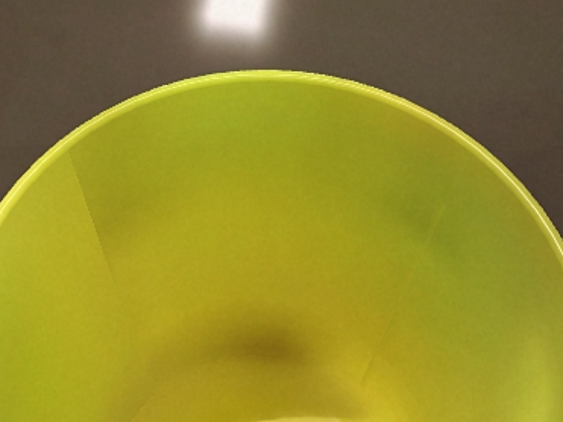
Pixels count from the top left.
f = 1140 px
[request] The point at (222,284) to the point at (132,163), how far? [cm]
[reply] They're about 4.3 centimetres apart.
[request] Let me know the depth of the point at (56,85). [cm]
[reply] Looks like 24.5 centimetres.
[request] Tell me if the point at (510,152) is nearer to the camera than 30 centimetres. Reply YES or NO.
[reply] YES
